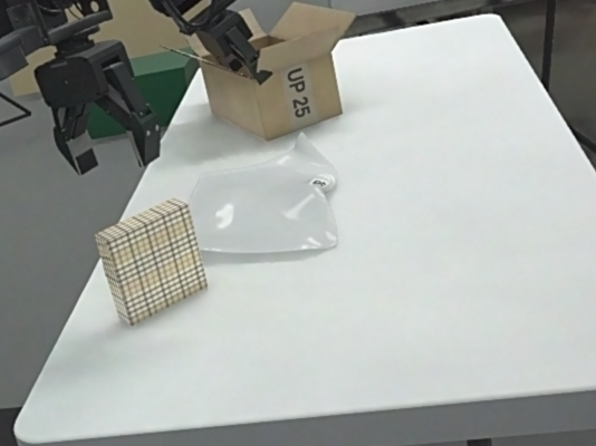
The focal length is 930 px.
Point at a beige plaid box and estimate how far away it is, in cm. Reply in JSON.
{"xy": [163, 235], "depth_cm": 97.6}
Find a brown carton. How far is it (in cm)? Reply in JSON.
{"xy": [266, 115], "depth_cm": 139.5}
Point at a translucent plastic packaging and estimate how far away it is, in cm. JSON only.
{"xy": [240, 200], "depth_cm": 120.9}
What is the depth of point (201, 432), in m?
0.799
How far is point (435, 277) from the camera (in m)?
0.936
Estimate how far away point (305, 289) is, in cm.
97.1
